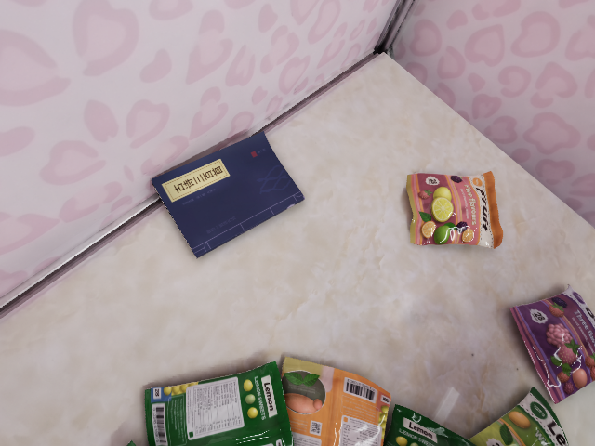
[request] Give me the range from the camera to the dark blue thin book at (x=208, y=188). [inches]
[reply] Approximately 19 in
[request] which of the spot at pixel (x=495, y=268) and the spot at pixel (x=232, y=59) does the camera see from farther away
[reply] The spot at pixel (x=495, y=268)
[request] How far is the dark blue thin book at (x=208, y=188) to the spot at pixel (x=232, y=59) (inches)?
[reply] Approximately 7 in
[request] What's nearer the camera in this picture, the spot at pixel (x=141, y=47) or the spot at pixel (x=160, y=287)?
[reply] The spot at pixel (x=141, y=47)
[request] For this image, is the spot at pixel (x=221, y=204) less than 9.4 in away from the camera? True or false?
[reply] False
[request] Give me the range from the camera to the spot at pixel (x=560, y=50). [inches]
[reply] Approximately 21 in
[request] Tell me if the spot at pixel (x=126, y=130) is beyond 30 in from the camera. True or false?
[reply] False
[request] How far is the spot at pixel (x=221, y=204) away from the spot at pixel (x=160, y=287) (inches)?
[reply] Approximately 5 in
